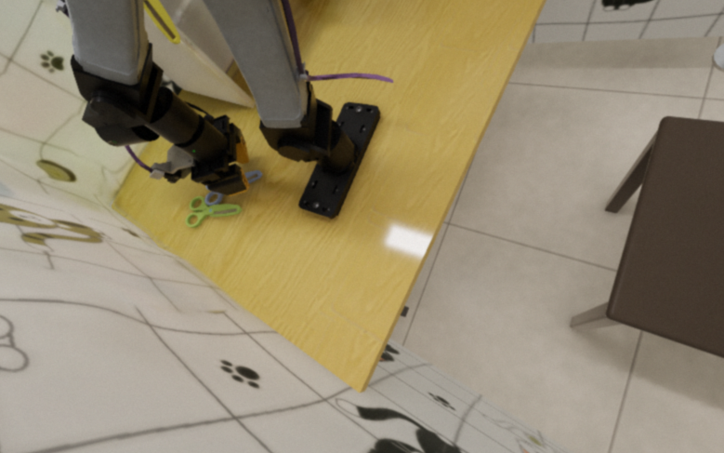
Prompt: If you measured from the camera, would pixel [125, 29] or pixel [643, 195] be closer? Format: JSON
Response: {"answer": "pixel [125, 29]"}

Prompt: Can you tell how far the green scissors at [213, 209] is from the camera (mm)? Format: JSON
Response: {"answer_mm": 634}

Prompt: How much is the distance from pixel [154, 40] to the green scissors at [213, 209] (mm)? Format: JSON
Response: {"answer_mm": 306}

